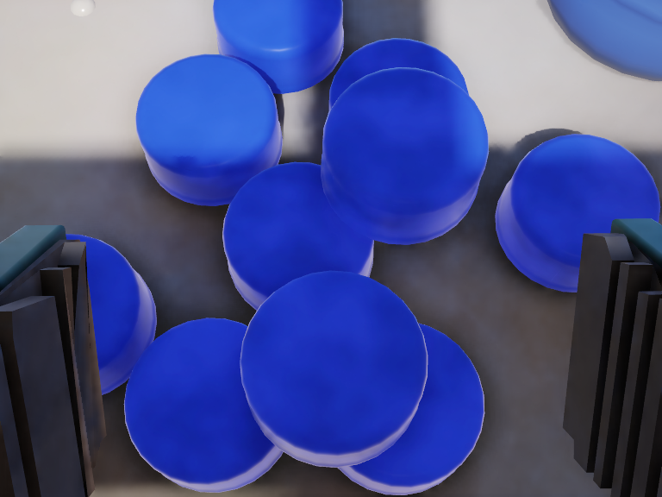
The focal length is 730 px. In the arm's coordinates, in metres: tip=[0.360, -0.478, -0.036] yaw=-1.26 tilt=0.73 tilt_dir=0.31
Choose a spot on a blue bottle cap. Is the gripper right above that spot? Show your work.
Blue bottle cap: pixel (351, 374)
Spot straight below the gripper: (336, 390)
Error right in the picture ≈ 0.003 m
Error up in the picture ≈ 0.002 m
Picture right, in the arm's axes = (cos(yaw), sin(yaw)) = (cos(-1.26), sin(-1.26)) = (0.306, -0.952)
Picture up, in the arm's axes = (-sin(yaw), cos(yaw)) = (0.952, 0.306)
Move = error right * picture right + error up * picture up = 0.003 * (0.306, -0.952) + 0.002 * (0.952, 0.306) = (0.003, -0.002) m
Goal = tip + move = (0.360, -0.478) + (0.003, -0.002) = (0.363, -0.480) m
Length of the move = sqrt(0.003^2 + (-0.002)^2) = 0.004 m
Lined up (within 0.02 m)? 0.004 < 0.02, so yes
